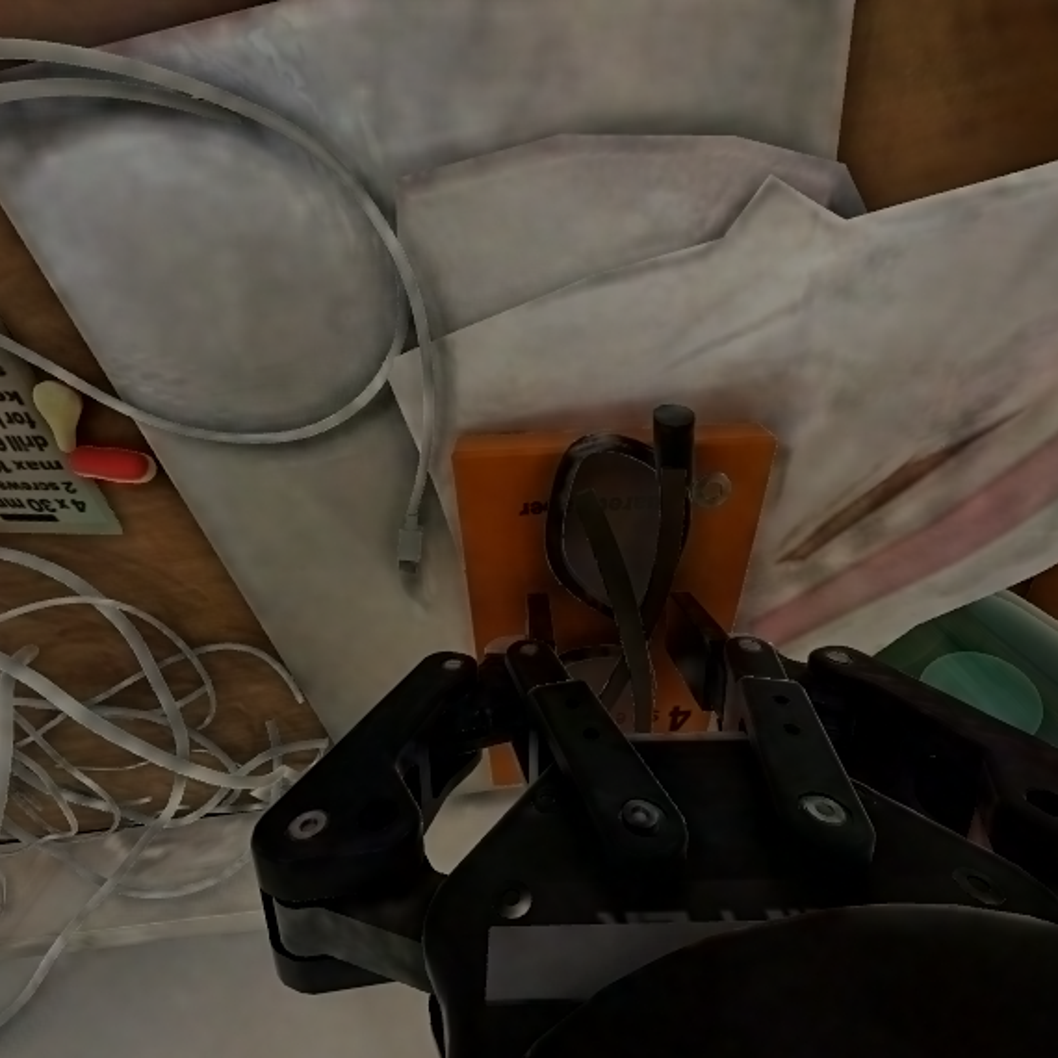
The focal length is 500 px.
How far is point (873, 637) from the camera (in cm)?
18.7
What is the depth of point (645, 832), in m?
0.065
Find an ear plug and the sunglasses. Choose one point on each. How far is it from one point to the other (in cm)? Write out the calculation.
Ear plug: pixel (56, 396), depth ≈ 15.5 cm
Sunglasses: pixel (628, 498), depth ≈ 14.0 cm
Offset in the image plane ≈ 17.8 cm
Depth offset = 15.5 - 14.0 = 1.5 cm
Total distance = √(offset in the image plane² + depth offset²) = √(17.8² + 1.5²) = 17.9 cm
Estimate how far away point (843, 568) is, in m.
0.183
